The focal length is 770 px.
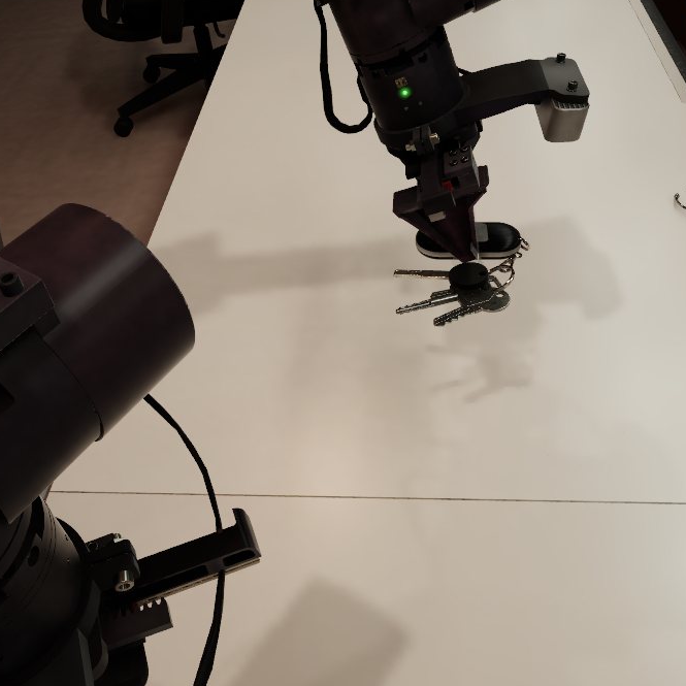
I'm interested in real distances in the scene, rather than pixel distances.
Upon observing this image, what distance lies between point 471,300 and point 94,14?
6.682 ft

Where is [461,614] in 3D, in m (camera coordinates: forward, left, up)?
(0.461, -0.069, -0.159)

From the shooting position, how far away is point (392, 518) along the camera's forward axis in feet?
1.673

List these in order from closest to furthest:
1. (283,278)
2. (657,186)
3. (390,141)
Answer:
(390,141) → (283,278) → (657,186)

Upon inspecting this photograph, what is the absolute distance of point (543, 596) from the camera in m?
0.465

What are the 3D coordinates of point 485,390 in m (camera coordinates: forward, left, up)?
(0.580, -0.105, -0.035)

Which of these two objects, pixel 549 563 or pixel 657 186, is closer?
pixel 549 563

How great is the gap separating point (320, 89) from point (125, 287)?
0.795m

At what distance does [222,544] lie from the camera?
0.278m

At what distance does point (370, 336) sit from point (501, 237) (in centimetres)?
14.4

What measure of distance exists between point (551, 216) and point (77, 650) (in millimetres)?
595

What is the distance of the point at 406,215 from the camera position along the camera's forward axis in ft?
1.608

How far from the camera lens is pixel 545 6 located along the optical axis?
3.442 ft

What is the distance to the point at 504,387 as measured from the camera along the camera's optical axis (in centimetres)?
58.0

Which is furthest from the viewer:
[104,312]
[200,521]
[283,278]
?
[283,278]

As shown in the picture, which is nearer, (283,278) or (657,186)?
(283,278)

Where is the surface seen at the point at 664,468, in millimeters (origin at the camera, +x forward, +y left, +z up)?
(520, -211, -82)

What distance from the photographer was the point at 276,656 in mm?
452

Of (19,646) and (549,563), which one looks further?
(549,563)

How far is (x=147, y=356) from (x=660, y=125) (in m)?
0.746

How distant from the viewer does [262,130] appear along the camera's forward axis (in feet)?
2.908

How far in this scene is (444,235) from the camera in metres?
0.522

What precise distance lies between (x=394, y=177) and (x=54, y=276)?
621 millimetres
